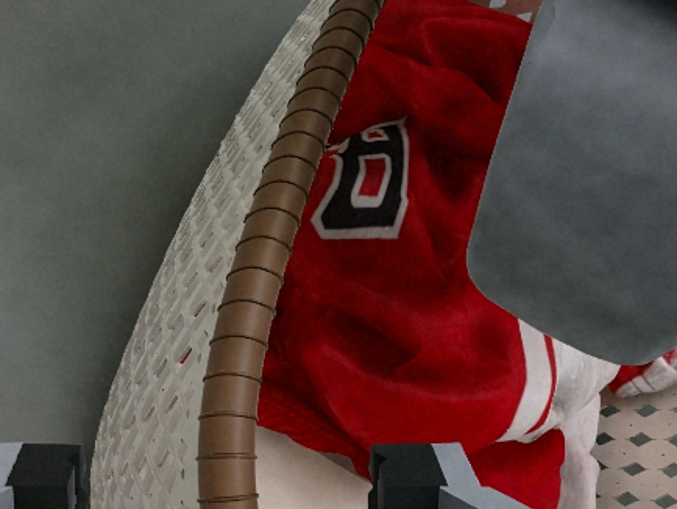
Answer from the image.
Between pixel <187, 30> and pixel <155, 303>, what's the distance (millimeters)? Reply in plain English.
~134 mm
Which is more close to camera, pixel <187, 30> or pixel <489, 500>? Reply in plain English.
I'd say pixel <489, 500>.
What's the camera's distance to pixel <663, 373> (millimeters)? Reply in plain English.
Depth: 408 mm.
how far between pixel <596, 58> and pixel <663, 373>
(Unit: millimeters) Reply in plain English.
About 279 mm apart.
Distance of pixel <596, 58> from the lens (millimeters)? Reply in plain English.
Its depth is about 153 mm.
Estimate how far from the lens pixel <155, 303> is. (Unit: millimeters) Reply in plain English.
Estimated at 301 mm.
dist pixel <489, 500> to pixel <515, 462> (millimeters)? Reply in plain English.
224 mm or so.
